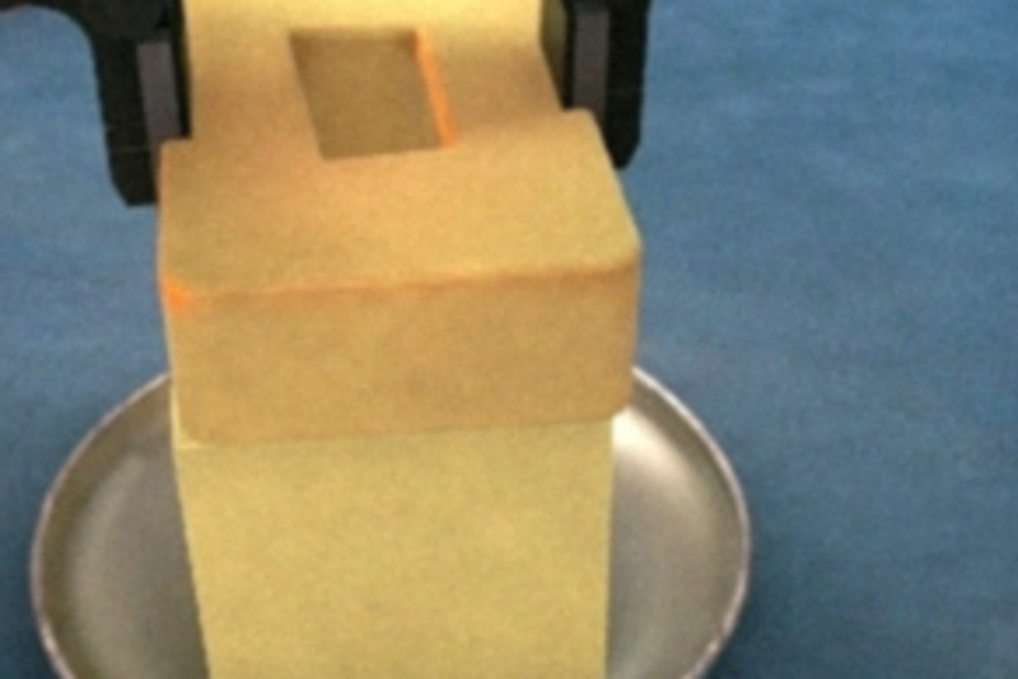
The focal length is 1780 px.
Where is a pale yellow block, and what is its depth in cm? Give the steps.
Position in the image: (484, 271)
Edge pixels: (161, 203), (615, 175)
Size in pixels = √((615 - 161)² + (203 - 175)²) = 455 px
Physical size ≈ 6.6 cm
Depth = focal length × physical size / size in pixels = 1780 × 6.6 / 455 = 25.8 cm
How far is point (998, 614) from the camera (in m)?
0.337
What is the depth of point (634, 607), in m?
0.339
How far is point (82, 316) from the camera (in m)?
0.421
